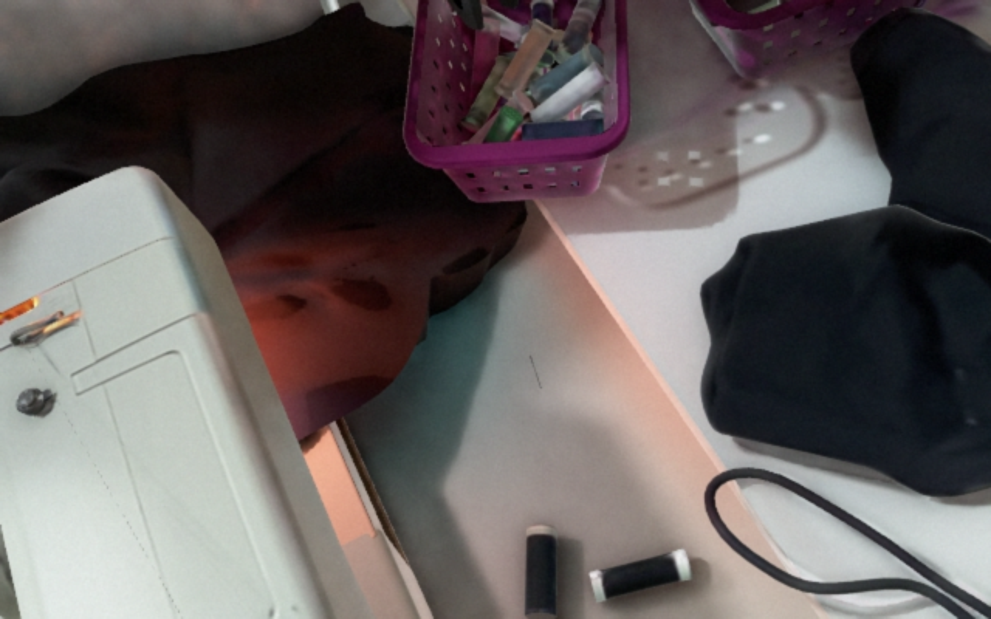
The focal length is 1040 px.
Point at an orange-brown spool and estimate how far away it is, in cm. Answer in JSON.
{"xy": [541, 37], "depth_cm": 67.5}
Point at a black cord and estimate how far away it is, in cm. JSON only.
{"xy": [976, 602], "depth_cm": 50.9}
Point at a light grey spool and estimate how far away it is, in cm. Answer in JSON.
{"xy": [553, 112], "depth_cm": 66.3}
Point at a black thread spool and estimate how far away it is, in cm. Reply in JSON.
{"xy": [534, 581], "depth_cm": 61.5}
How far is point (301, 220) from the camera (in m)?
0.681
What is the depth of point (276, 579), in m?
0.367
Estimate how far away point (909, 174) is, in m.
0.629
